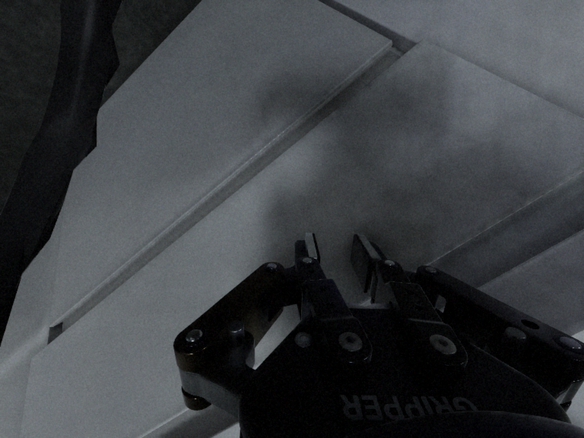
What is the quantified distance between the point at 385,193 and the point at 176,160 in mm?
309

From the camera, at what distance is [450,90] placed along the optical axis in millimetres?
182

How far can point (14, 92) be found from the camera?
0.62 meters

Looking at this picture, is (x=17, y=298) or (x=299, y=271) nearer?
(x=299, y=271)

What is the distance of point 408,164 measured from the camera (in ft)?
0.58

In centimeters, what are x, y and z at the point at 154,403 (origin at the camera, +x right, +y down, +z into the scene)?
(-12.0, 16.1, 21.0)

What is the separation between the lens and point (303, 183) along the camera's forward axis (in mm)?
216

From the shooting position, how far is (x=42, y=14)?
1.775 ft

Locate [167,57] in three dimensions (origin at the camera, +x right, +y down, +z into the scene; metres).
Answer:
(-0.268, -0.349, 0.518)

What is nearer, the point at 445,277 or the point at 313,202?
the point at 445,277

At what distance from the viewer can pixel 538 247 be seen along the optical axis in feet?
0.50

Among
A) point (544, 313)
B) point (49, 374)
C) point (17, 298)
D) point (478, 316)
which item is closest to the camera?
point (478, 316)

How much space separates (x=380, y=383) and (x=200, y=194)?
0.944ft

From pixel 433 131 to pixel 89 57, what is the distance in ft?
0.64

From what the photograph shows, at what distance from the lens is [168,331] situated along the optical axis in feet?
0.76

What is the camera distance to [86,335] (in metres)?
0.29

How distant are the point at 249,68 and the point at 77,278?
16.34 inches

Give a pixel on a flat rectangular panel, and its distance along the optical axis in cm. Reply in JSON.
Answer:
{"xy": [304, 55], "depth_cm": 30.3}
